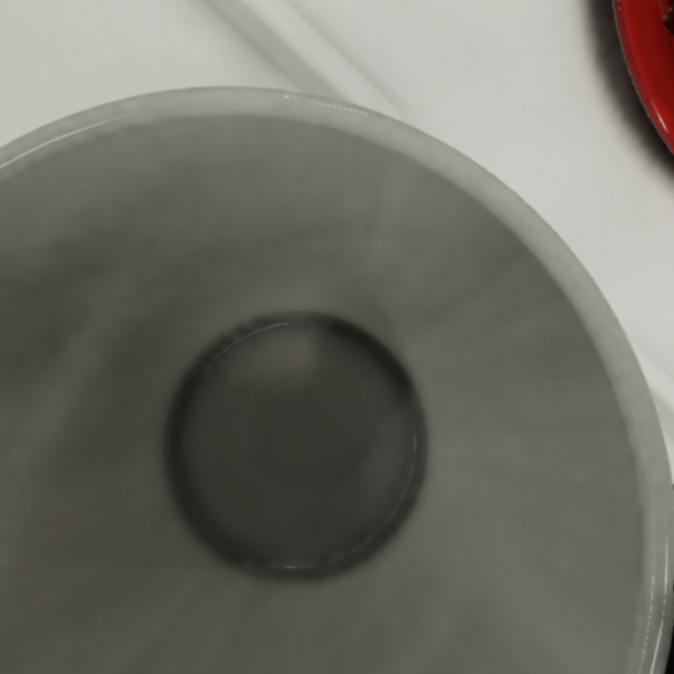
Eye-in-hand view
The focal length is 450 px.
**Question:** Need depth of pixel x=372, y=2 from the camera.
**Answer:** Close to 0.212 m.

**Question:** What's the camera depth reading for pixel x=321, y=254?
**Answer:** I'd estimate 0.081 m.

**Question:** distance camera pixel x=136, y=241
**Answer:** About 0.066 m from the camera.

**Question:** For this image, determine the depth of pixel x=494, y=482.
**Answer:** About 0.073 m.

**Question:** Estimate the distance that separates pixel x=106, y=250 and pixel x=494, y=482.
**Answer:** Looks like 0.069 m.

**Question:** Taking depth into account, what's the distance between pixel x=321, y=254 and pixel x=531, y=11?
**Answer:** Around 0.227 m, point to point.

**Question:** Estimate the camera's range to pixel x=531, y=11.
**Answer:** Around 0.224 m.

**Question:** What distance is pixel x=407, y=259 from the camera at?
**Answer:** I'd say 0.067 m.

